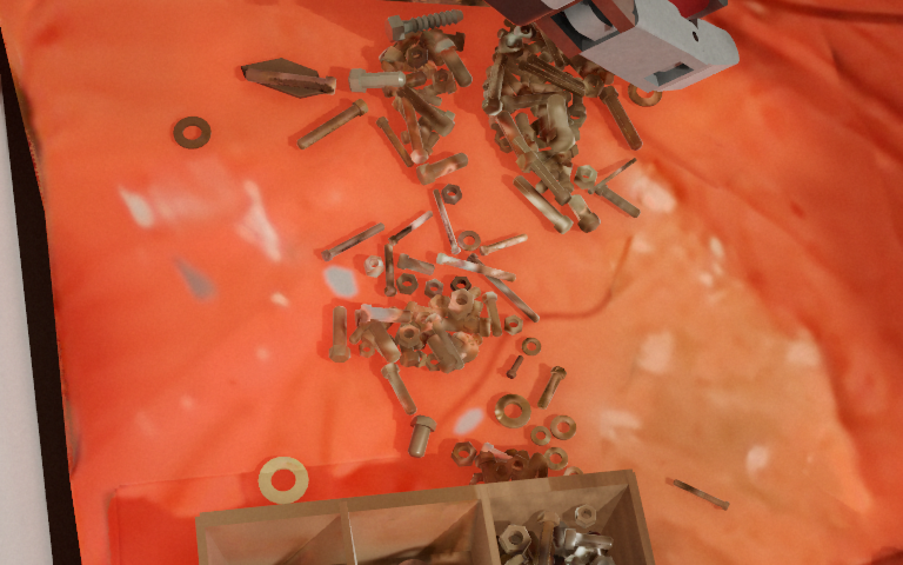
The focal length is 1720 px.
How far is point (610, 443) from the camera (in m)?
0.840
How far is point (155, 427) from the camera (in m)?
0.828
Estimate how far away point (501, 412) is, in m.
0.839
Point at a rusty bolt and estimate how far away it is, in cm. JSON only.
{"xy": [556, 104], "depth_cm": 90.8}
